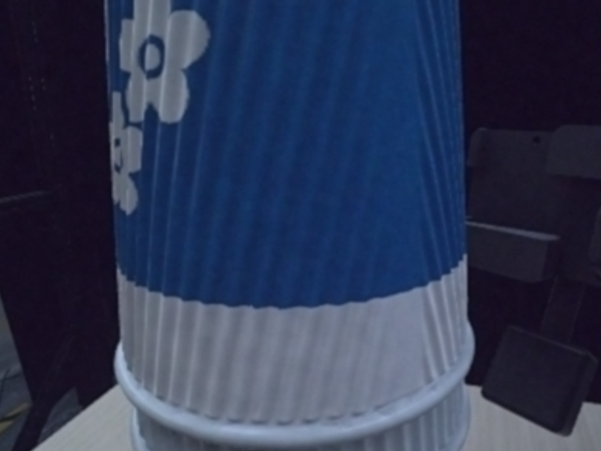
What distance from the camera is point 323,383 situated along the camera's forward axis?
0.072m

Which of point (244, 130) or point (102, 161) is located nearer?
point (244, 130)

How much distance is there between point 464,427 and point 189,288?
0.213 feet

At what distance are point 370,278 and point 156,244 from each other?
33 mm

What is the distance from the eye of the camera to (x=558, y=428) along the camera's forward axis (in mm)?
201

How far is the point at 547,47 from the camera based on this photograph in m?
1.263

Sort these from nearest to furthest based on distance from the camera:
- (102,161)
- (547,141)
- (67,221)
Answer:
1. (547,141)
2. (67,221)
3. (102,161)

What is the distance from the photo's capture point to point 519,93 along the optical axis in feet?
4.258

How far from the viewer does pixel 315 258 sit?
0.225 feet

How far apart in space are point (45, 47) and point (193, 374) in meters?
1.502

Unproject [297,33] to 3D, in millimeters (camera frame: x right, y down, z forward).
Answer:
(0, -25, 64)

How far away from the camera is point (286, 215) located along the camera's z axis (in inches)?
2.66

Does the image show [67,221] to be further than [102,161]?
No

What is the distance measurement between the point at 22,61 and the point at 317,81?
1526 mm

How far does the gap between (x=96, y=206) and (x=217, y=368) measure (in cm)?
180.6

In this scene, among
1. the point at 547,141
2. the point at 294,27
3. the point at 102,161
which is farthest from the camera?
the point at 102,161

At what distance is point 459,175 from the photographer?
8.4cm

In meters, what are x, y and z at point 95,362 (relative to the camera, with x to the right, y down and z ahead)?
(-0.649, 0.438, 1.542)

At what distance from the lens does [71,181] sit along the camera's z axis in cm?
142.2

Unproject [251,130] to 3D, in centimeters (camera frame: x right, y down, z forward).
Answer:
(-0.7, -1.3, 6.6)

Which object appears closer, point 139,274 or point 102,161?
point 139,274

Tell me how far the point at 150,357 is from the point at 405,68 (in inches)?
2.44

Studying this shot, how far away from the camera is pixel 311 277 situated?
2.72 inches
